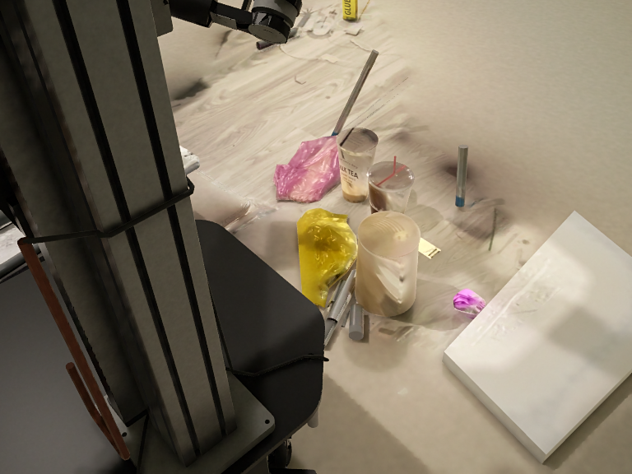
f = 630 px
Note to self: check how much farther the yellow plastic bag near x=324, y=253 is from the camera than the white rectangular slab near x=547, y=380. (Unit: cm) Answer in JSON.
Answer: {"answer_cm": 24.8}
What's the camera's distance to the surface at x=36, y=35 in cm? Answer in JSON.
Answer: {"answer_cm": 38.4}
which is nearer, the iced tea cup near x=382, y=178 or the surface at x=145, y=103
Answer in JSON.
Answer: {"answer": "surface at x=145, y=103"}
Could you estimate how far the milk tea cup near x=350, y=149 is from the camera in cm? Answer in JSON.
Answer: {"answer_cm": 152.2}
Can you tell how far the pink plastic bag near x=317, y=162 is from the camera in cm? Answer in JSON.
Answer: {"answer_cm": 172.8}
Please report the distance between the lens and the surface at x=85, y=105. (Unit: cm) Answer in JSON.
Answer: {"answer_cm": 43.1}
